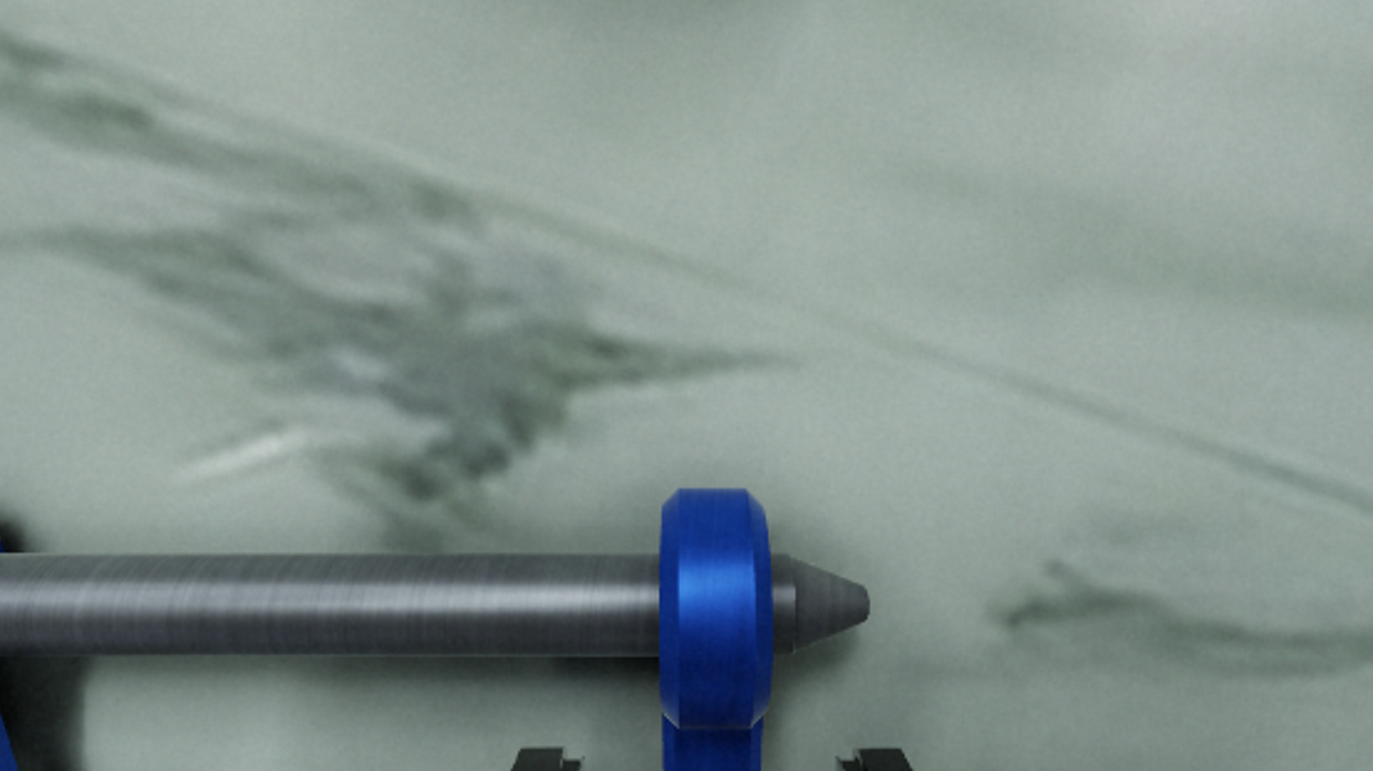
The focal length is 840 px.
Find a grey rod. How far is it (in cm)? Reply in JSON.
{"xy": [548, 601], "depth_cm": 9.6}
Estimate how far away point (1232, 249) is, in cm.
10.4
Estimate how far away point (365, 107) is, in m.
0.100
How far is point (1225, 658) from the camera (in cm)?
11.9
